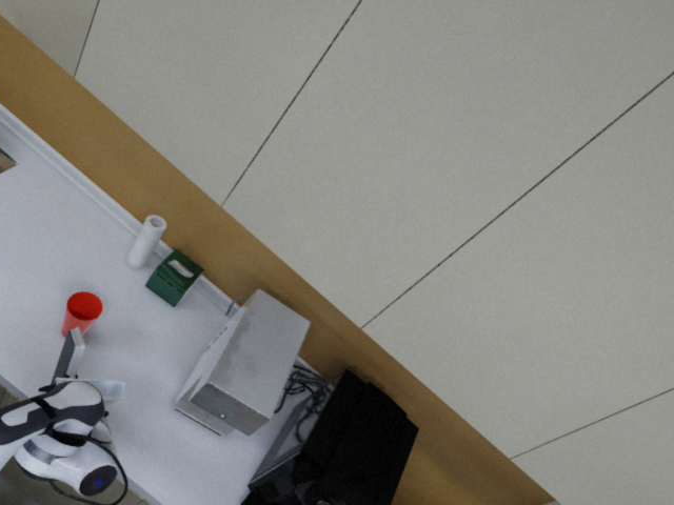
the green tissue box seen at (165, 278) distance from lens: 5.6 feet
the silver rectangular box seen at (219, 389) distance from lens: 4.2 feet
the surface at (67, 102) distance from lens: 5.5 feet
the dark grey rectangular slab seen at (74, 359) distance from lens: 4.2 feet
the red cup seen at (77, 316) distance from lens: 5.1 feet
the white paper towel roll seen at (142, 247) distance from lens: 5.6 feet
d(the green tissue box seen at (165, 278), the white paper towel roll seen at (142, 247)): 0.4 feet
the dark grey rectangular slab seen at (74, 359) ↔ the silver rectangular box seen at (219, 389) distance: 1.1 feet
